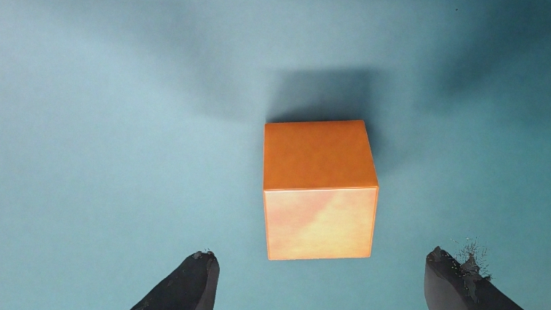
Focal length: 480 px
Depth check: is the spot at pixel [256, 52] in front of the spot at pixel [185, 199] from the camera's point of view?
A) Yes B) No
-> A) Yes
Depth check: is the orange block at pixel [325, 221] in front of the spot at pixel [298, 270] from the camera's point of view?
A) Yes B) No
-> A) Yes
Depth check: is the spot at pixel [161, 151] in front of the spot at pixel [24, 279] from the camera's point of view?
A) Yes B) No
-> A) Yes
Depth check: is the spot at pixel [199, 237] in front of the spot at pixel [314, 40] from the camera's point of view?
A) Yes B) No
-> B) No
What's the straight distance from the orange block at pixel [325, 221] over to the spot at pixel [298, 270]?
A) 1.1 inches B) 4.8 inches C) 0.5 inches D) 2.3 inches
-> D) 2.3 inches
